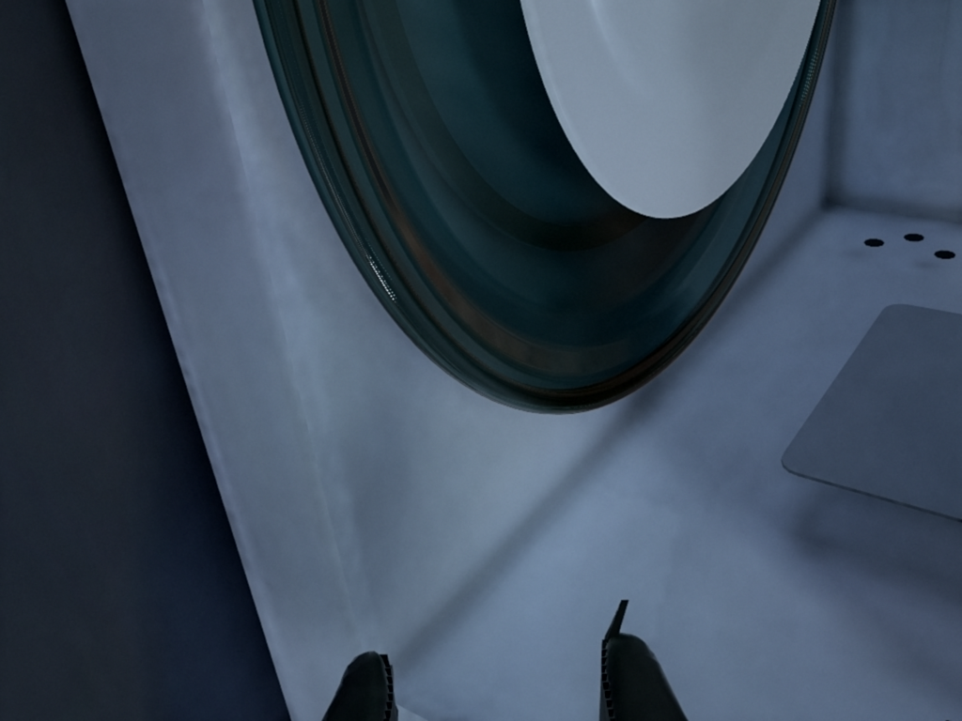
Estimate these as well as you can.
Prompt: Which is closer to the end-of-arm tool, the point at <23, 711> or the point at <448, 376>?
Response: the point at <448, 376>

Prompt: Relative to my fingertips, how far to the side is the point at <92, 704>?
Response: left 84 mm

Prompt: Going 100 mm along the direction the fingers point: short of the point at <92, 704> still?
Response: no

